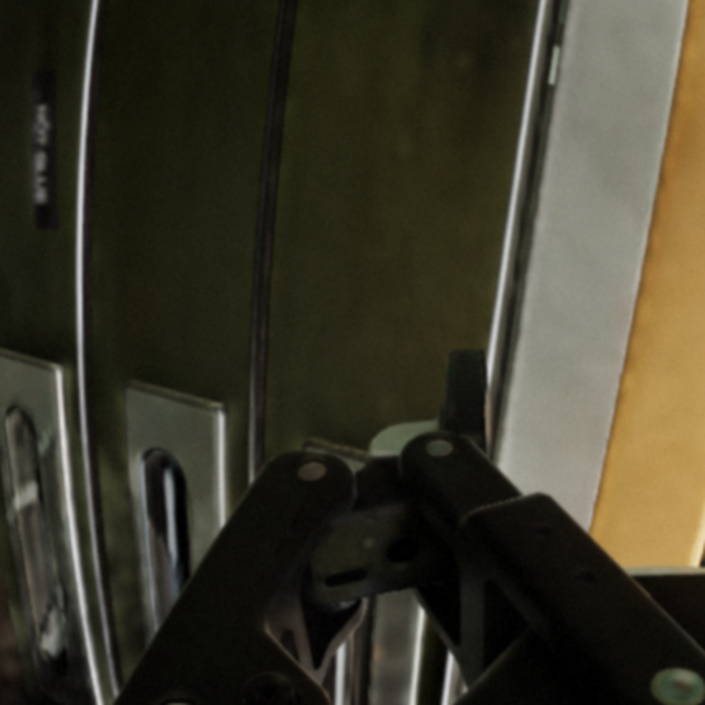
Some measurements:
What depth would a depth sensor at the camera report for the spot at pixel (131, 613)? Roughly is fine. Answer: 37 cm.
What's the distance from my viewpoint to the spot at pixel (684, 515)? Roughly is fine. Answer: 23 cm.
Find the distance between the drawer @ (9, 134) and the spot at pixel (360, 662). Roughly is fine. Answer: 27 cm.
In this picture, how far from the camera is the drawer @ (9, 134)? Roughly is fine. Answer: 33 cm.
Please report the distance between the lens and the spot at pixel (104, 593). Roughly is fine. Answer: 37 cm.
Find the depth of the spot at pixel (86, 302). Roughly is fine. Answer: 33 cm.
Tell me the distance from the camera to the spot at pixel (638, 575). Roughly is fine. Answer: 9 cm.
